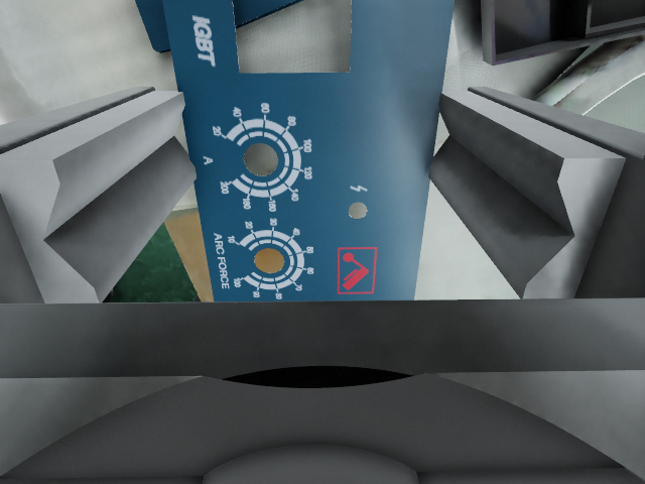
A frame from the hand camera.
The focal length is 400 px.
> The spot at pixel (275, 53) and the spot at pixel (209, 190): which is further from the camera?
The spot at pixel (275, 53).
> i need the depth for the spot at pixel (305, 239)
11.3 centimetres.
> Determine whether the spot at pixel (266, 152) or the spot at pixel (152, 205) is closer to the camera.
The spot at pixel (152, 205).
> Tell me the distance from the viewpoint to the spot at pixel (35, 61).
13.7 centimetres.
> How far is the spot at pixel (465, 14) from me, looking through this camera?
12.6 centimetres.
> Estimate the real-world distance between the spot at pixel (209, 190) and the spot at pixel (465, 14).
9.7 centimetres.
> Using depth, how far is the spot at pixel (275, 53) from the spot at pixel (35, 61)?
8.3 centimetres.
